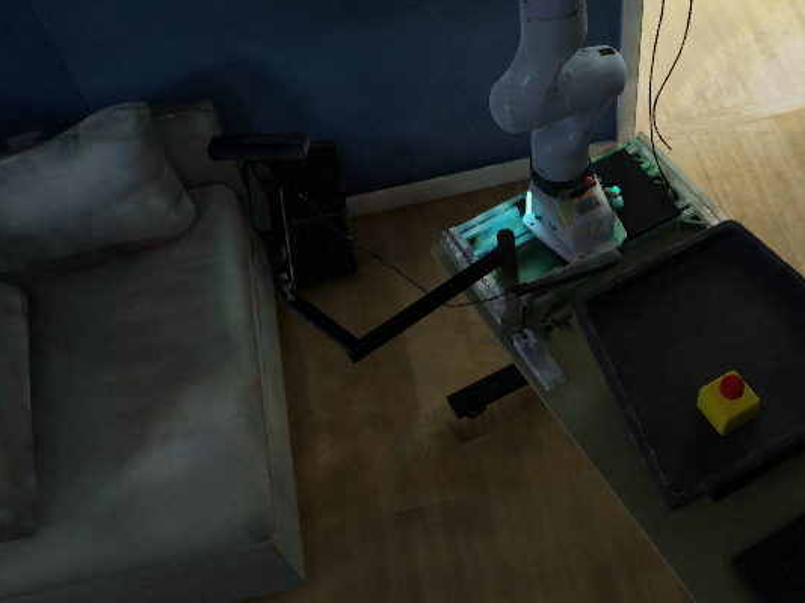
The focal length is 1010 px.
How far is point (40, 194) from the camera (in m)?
2.441
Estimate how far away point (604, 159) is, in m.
2.151
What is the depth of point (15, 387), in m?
2.298
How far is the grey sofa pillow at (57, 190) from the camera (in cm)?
250.1
